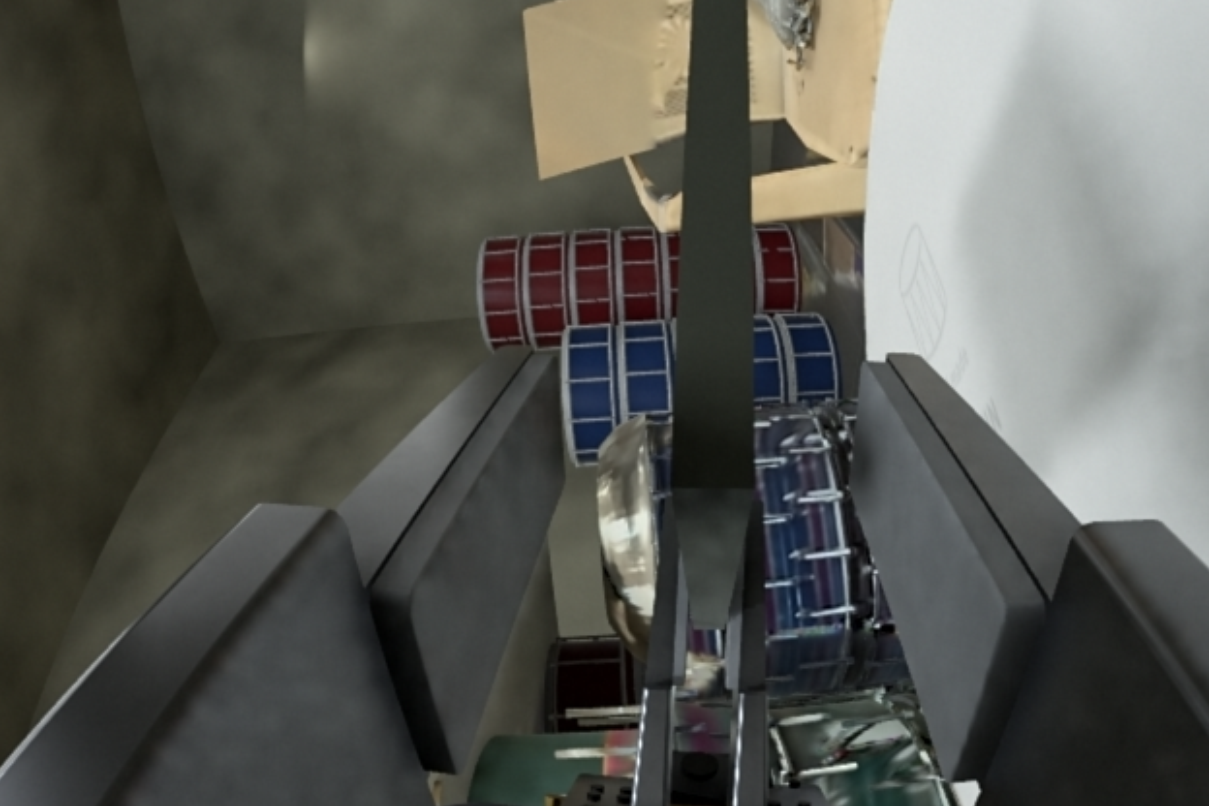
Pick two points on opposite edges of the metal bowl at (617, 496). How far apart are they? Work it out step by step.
Actual span ~ 35.0 cm
Edge pixels: (619, 424), (634, 656)
Apparent span = sqrt((634 - 619)**2 + (656 - 424)**2) = 232 px
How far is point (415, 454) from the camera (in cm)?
5.7
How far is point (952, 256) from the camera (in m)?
0.365
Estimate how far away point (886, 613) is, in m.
0.961
